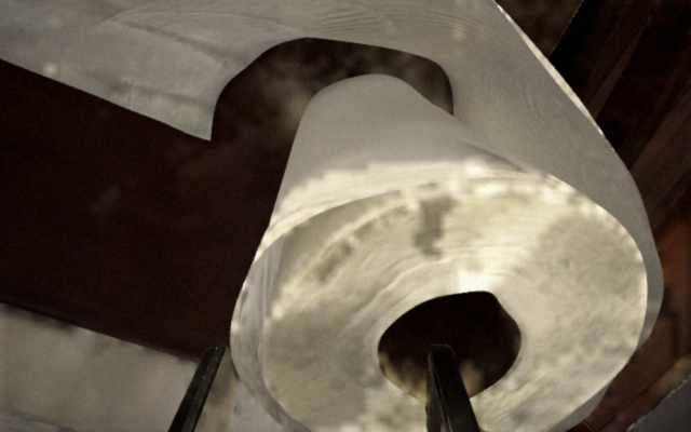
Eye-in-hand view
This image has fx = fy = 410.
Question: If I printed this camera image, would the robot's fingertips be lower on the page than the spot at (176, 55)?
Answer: Yes

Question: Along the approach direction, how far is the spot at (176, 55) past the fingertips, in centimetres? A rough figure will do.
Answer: 19 cm

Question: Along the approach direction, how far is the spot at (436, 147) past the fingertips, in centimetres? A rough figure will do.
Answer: 4 cm

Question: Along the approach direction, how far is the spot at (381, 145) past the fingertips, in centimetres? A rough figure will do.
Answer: 5 cm

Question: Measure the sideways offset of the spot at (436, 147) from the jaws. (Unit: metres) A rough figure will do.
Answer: Right: 0.03 m

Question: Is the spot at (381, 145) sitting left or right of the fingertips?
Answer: Right

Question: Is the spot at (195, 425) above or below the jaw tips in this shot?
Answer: Below

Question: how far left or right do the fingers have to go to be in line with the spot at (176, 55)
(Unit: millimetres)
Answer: Left: 105 mm

